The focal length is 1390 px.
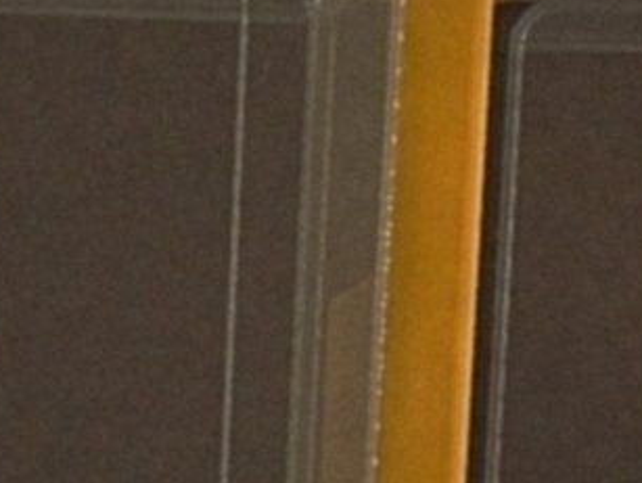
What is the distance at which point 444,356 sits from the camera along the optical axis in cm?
16.4

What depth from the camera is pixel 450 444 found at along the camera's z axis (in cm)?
16.5

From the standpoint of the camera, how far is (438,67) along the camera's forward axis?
0.160 m

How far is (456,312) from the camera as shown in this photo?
16.3cm

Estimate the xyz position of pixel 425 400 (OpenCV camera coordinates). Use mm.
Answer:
(12, 19, 164)

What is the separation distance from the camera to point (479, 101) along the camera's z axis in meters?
0.161

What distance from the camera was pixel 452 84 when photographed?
0.525ft

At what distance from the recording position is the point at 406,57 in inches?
6.28

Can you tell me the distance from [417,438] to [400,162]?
0.033 m

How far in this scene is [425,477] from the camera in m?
0.165

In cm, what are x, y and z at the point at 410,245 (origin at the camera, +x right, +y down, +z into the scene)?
(1.0, 0.0, 16.2)

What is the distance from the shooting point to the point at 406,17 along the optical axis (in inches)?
6.26

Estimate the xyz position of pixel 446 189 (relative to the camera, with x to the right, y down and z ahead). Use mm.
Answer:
(14, -6, 161)
